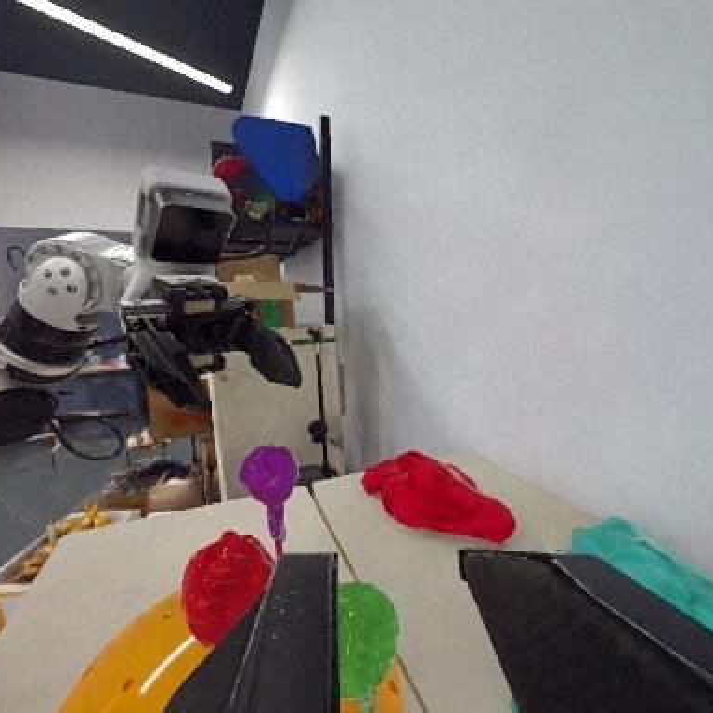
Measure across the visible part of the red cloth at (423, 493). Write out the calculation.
Actual size ≈ 26.6 cm
Edge pixels: (364, 471), (515, 527)
Size in the image = sqrt((515 - 364)^2 + (527 - 471)^2) = 161 px
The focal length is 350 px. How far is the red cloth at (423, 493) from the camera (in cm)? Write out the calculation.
Depth = focal length * actual size / size in the image = 350 * 26.6 / 161 = 57.8 cm
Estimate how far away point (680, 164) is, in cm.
44.8
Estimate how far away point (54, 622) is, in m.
0.410
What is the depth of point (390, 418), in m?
1.215
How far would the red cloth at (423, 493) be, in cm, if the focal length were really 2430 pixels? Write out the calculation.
Depth = focal length * actual size / size in the image = 2430 * 26.6 / 161 = 401.5 cm
